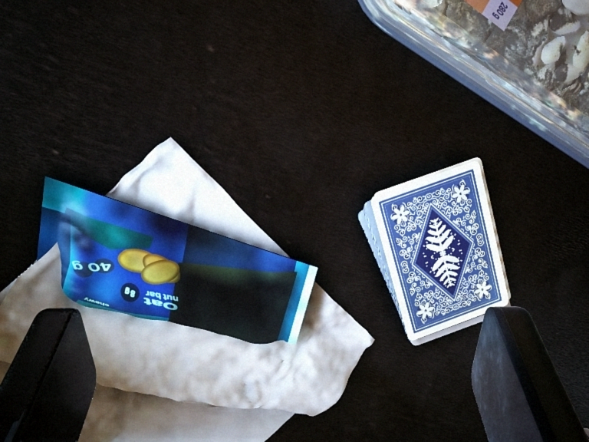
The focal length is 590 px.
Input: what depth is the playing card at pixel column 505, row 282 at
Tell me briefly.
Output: Approximately 342 millimeters.
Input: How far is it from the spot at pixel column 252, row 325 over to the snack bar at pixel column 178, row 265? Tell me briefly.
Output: Close to 52 millimeters.
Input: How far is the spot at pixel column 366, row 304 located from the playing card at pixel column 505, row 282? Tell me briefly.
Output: Just about 81 millimeters.
